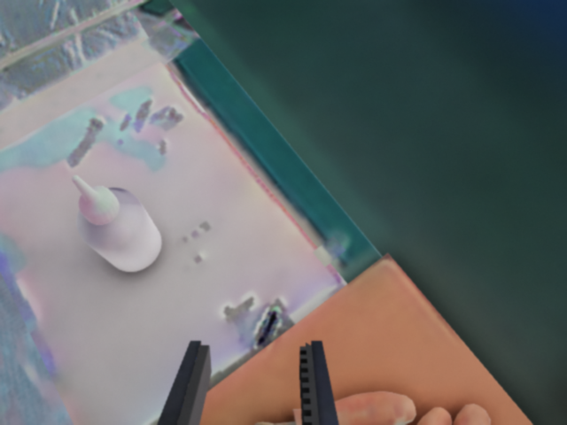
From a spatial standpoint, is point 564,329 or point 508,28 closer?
point 564,329

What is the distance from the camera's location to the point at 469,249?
27.1 cm

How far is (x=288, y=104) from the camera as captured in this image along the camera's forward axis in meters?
0.316

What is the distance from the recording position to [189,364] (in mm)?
126

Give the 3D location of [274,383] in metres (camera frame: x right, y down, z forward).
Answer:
(-0.005, 0.093, 0.224)

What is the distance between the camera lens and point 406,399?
20.6cm

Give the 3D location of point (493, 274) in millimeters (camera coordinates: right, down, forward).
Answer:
(134, 39, 265)

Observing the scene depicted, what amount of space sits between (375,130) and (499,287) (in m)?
0.136

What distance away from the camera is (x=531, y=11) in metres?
0.348

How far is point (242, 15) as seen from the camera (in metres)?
0.351

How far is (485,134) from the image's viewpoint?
30.4 cm

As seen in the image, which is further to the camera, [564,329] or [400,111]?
[400,111]

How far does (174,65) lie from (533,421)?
0.330 metres

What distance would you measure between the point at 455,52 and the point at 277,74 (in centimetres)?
14.5

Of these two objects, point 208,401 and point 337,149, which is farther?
point 337,149

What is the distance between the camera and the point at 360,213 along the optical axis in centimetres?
28.2

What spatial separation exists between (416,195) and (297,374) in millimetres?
145

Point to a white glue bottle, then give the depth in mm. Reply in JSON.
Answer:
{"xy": [120, 245], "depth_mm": 206}
